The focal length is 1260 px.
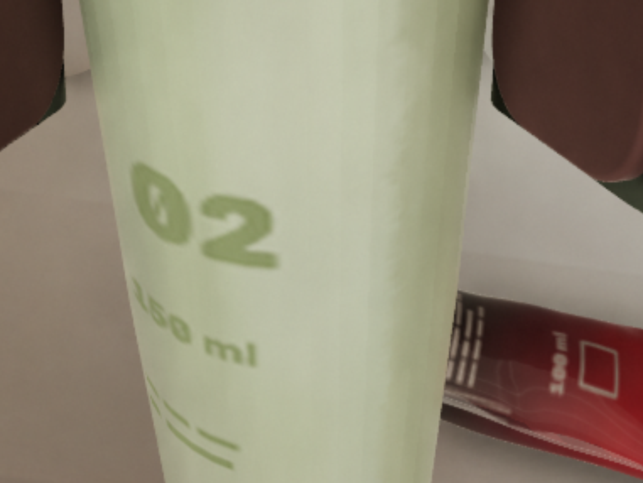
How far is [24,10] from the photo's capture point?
0.127 metres

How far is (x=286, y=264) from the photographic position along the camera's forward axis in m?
0.144

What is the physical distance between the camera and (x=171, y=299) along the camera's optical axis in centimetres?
15.6

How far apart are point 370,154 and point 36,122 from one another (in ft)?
0.117

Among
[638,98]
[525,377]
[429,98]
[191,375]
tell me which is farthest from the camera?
[525,377]

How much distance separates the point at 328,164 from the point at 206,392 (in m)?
0.045

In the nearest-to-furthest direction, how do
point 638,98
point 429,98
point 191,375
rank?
point 638,98
point 429,98
point 191,375

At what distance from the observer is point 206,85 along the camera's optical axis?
127 mm

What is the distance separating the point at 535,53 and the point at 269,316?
4.5cm

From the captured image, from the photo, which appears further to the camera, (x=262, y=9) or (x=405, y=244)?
(x=405, y=244)

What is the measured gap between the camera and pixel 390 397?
168 mm

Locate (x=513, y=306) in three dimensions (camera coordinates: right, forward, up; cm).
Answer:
(4.7, 31.4, -1.6)

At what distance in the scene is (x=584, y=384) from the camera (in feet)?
0.994

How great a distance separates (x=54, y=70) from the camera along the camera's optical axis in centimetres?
13.6

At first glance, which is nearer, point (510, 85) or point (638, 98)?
point (638, 98)

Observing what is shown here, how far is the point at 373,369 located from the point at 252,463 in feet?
0.081

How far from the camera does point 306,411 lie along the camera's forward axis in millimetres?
164

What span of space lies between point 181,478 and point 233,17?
9.1 centimetres

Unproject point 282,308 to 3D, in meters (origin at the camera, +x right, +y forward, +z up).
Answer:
(-0.005, 0.149, -0.008)

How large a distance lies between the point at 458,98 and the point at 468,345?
16.8cm

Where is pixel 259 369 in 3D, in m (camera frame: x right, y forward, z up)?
(-0.008, 0.158, -0.016)

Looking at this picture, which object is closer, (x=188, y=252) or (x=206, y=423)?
(x=188, y=252)

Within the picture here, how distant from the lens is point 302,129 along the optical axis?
130 mm
